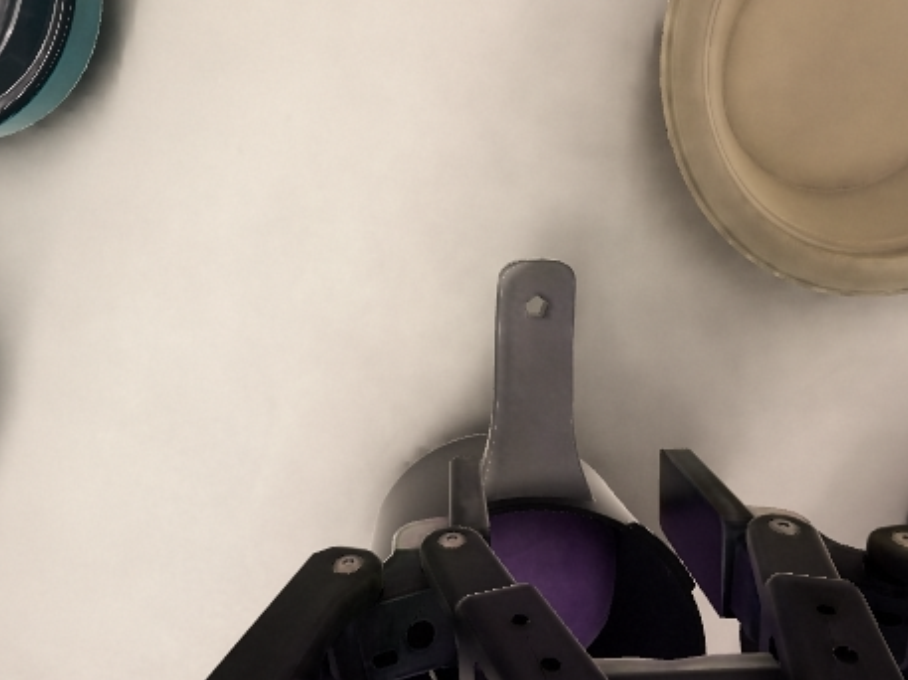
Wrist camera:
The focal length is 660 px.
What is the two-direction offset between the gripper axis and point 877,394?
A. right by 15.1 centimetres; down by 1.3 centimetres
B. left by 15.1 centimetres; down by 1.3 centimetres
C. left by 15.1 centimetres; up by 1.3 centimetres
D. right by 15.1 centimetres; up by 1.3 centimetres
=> A.
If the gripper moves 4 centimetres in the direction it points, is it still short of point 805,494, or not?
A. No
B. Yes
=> B.
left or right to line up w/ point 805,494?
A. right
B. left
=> A.
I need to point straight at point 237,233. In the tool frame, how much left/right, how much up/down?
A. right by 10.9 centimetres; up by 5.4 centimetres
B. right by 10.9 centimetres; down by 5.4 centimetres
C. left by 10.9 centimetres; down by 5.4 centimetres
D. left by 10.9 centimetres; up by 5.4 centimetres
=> D.
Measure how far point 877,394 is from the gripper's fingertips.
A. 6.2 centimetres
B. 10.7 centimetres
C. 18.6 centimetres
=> C.
